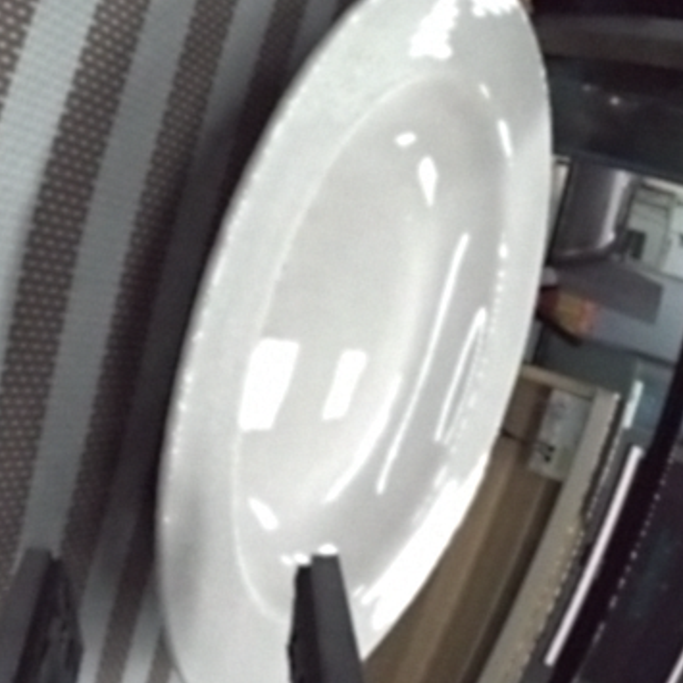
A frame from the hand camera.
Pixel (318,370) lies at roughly 184 mm from the camera.
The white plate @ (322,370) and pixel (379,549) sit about 77 mm from each other.
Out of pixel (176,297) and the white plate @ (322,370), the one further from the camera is the white plate @ (322,370).
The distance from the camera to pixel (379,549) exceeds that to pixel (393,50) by 102 mm.
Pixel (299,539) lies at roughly 202 mm from the camera.
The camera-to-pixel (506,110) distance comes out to 198 mm.
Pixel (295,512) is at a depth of 200 mm.
